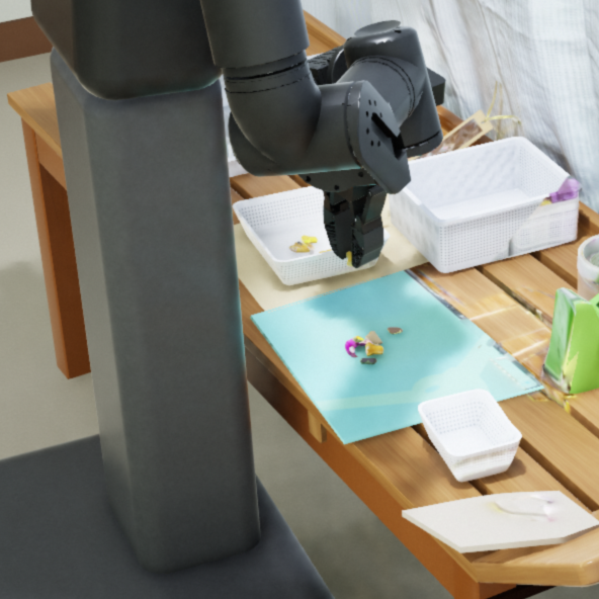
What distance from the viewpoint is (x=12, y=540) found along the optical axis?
233.3 cm

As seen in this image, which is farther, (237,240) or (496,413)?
(237,240)

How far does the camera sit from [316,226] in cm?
250.6

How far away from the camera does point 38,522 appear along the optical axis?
235.9 centimetres

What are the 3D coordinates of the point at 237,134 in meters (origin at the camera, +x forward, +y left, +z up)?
(1.834, 0.055, 0.146)

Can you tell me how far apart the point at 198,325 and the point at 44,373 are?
1.021 meters

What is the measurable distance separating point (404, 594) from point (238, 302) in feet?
2.043

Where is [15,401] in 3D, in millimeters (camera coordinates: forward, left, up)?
(3045, 417, -149)

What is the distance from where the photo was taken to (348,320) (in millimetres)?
2317

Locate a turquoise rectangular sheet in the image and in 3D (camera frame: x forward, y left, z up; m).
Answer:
(449, 361), at (2.231, -0.162, -0.067)

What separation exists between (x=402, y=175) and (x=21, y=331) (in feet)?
4.724

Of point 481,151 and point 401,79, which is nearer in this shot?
point 401,79

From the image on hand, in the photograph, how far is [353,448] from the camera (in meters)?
2.118

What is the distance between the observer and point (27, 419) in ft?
9.847

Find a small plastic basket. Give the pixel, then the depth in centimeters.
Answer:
(484, 437), 209.6 centimeters

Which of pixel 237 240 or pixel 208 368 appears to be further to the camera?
pixel 237 240

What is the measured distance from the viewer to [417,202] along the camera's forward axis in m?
2.398

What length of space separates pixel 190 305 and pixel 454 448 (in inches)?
12.01

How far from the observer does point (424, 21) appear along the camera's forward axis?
106.88 inches
